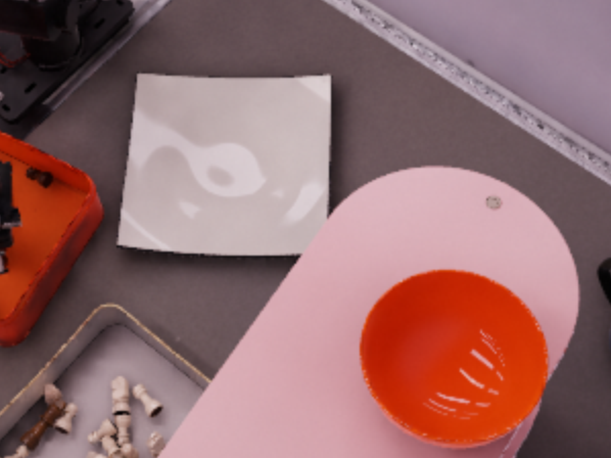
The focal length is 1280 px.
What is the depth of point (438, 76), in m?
1.37
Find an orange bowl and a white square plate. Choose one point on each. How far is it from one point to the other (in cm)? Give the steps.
Orange bowl: pixel (426, 346), depth ≈ 83.4 cm
White square plate: pixel (217, 182), depth ≈ 133.2 cm
Gap in the image plane ≈ 13.3 cm
Depth gap = 133.2 − 83.4 = 49.8 cm
Distance = √(gap in the image plane² + depth gap²) = √(13.3² + 49.8²) = 51.5 cm
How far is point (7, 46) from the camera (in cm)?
144.5
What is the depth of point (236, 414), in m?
0.84
